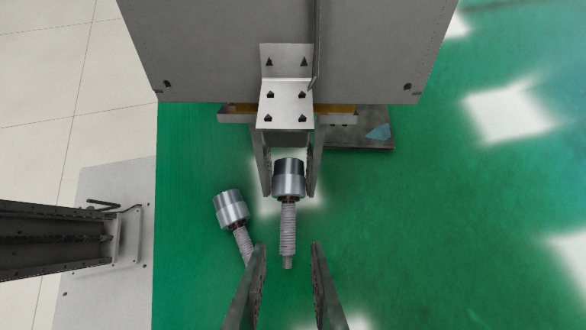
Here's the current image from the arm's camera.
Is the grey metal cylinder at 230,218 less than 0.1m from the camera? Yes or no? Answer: No.
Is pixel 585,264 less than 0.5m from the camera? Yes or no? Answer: Yes.
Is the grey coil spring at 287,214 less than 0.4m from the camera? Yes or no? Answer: Yes.
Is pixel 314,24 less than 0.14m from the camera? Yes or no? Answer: Yes.
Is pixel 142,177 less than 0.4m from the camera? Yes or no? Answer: No.
